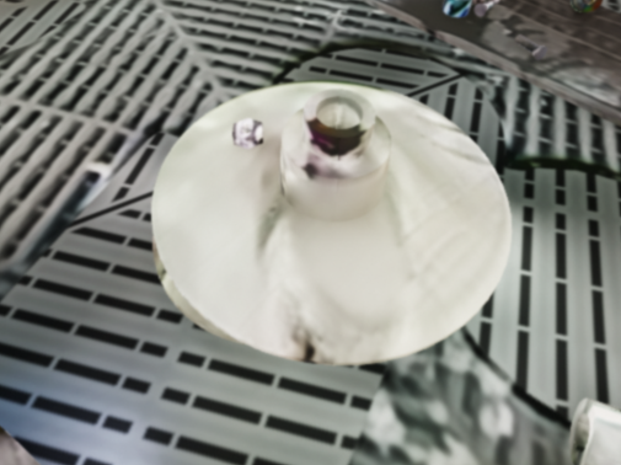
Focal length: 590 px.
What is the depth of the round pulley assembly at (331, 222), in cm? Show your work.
Physical span ≈ 13.2 cm
Opposite edges: (152, 222), (511, 222)
Span in pixels = 511 - 152 = 359 px
Distance = focal length * physical span / span in pixels = 590 * 13.2 / 359 = 21.7 cm
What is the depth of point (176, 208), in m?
0.218
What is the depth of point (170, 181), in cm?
22.7
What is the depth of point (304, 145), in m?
0.200
